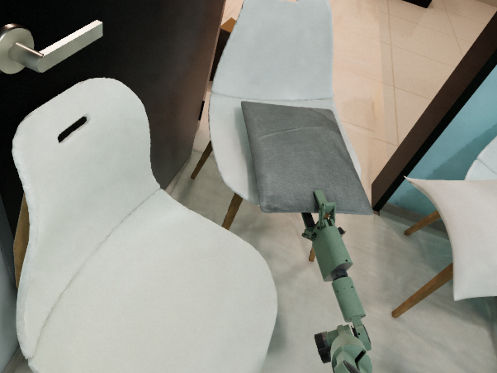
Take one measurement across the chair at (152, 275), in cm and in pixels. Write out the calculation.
True span ≈ 44.9 cm
Endpoints: (31, 370), (218, 224)
Span in the image = √((218 - 31)² + (370 - 224)²) = 237 px
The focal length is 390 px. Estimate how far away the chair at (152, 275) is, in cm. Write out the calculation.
Distance = focal length × true span / span in the image = 390 × 44.9 / 237 = 73.9 cm
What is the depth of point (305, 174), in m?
1.008
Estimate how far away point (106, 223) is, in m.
0.828
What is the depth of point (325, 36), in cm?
122.0
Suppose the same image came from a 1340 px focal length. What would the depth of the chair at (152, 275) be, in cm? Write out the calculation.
Distance = focal length × true span / span in the image = 1340 × 44.9 / 237 = 253.9 cm
